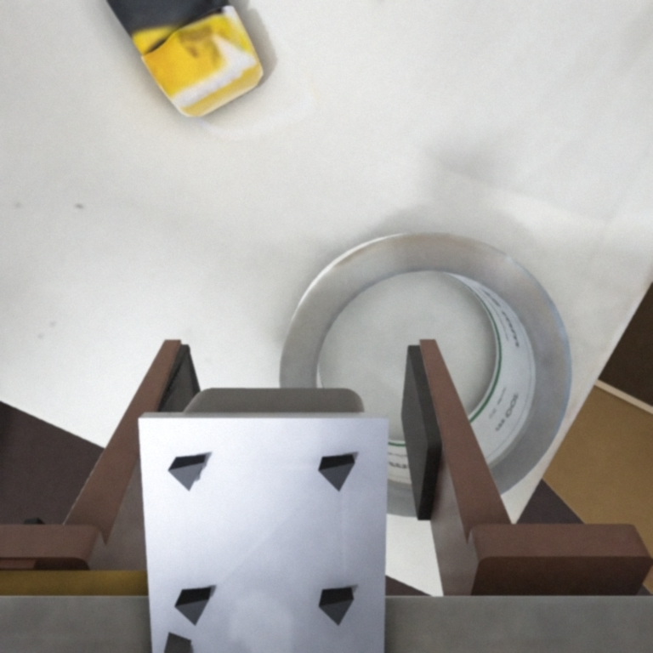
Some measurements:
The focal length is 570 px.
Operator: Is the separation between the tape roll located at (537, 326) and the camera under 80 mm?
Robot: nope
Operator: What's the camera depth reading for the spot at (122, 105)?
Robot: 234 mm
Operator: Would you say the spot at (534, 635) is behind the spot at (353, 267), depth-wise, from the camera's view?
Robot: nope
